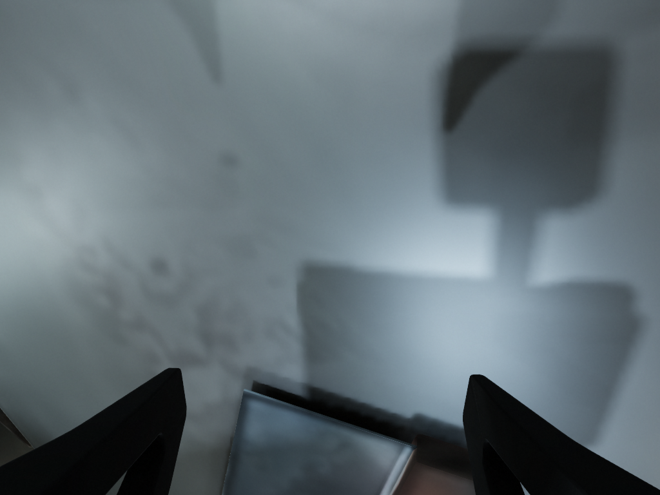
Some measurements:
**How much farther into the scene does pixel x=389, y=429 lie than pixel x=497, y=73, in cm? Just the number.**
8.0

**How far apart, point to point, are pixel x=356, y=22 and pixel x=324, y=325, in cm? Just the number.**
11.3

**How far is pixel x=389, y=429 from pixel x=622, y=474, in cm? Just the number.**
15.9

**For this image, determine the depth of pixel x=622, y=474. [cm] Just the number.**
6.9

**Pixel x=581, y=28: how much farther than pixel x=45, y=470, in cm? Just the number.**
6.3

